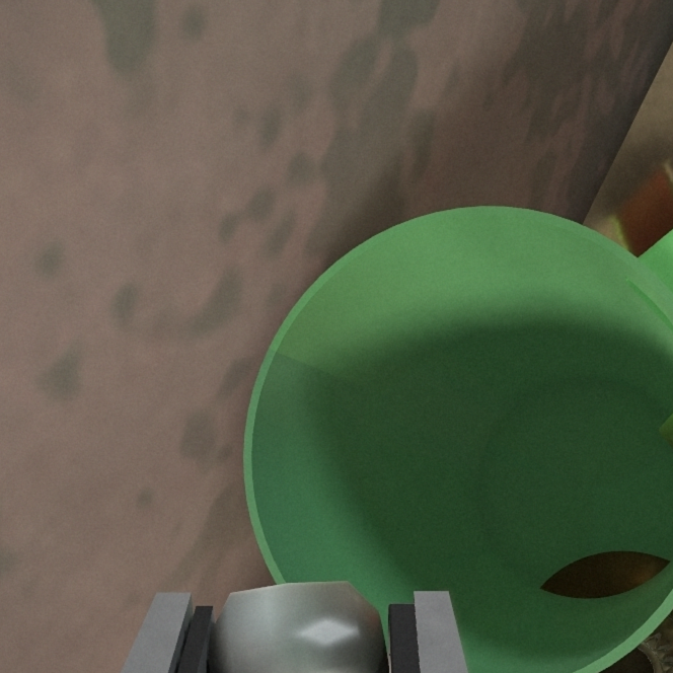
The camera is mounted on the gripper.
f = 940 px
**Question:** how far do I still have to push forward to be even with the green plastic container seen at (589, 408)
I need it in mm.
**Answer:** 282 mm

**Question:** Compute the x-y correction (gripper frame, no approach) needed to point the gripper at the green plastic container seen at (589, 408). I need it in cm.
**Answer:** 10.4 cm to the right; 9.3 cm down

